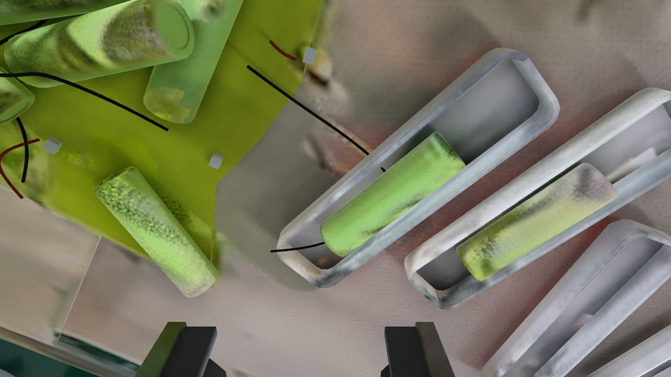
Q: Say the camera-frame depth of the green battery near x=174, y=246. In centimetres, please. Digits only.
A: 12.7
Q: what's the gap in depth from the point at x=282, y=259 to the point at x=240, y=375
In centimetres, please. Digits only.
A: 5.2
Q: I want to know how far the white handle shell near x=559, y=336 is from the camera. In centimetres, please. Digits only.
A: 16.3
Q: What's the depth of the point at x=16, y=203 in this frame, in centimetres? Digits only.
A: 13.5
